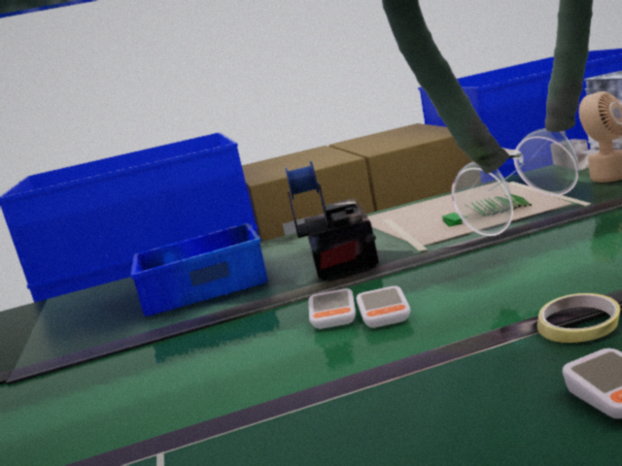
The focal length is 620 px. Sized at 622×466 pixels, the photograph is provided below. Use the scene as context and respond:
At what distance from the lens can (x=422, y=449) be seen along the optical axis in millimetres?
610

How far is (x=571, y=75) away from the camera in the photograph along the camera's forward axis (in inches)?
42.94

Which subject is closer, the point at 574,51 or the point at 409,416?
the point at 409,416

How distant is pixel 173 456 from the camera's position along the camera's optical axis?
68.2cm

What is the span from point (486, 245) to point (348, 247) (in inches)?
9.85

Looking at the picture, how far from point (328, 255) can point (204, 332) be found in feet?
0.842

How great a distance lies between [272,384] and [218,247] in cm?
53.3

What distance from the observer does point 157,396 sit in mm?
837

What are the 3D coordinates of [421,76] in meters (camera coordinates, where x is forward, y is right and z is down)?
(1.028, 0.182, -0.258)

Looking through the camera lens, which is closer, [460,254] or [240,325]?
[240,325]

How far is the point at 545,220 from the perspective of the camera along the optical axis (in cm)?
118.6

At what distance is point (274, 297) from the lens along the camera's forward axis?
3.564 feet

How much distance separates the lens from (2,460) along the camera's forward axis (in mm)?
761

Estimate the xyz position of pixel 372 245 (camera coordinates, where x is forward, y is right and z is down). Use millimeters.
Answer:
(1122, 111, 22)

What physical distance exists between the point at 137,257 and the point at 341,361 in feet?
1.868

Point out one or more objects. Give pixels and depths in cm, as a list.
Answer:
- blue bin (206, 279): 113.7 cm
- black machine (331, 243): 111.0 cm
- yellow tape roll (545, 310): 79.1 cm
- beige fan (600, 127): 131.2 cm

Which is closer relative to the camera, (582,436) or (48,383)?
(582,436)

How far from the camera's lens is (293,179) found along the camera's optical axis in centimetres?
111.1
